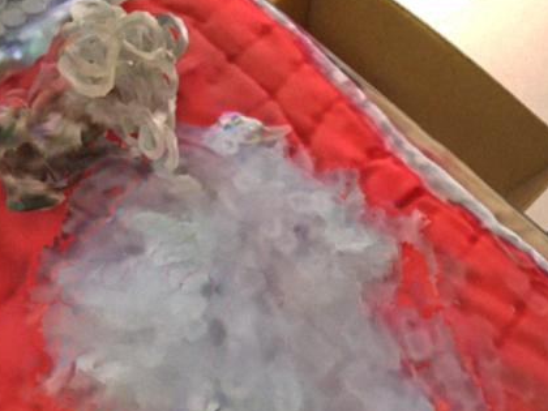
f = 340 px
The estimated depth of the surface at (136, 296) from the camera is 11.8 cm.
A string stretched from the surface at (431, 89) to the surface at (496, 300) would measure 50.0 cm.
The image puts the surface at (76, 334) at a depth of 11.5 cm.
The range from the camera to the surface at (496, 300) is 13.1 cm.
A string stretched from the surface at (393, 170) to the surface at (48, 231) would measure 14.5 cm.
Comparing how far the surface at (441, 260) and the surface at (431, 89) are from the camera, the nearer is the surface at (441, 260).
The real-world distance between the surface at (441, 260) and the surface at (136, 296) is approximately 11.9 cm.
